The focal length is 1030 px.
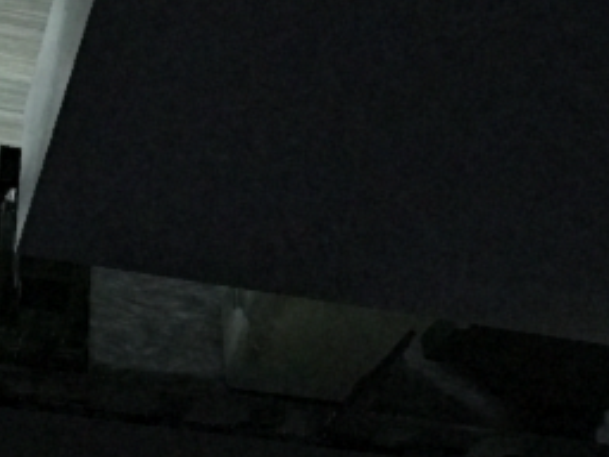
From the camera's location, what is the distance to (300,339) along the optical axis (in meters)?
2.002

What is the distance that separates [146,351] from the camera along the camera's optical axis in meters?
2.115

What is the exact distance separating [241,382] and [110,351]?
274 mm

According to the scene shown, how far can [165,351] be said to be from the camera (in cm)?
213.4

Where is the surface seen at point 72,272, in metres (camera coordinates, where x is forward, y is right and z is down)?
(2.153, -0.487, 0.091)

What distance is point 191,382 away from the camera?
2115 millimetres

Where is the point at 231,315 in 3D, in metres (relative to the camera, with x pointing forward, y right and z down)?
(2.165, -0.149, 0.181)

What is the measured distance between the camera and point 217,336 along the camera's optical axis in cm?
221.2

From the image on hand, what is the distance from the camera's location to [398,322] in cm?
198.8

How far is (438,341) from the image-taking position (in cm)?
235.7

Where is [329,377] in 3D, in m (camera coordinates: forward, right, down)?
(2.132, 0.049, 0.301)

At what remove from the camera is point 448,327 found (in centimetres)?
233.1

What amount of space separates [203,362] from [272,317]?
0.273 m

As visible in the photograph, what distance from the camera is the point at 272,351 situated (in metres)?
2.027

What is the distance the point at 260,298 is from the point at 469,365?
0.633 m
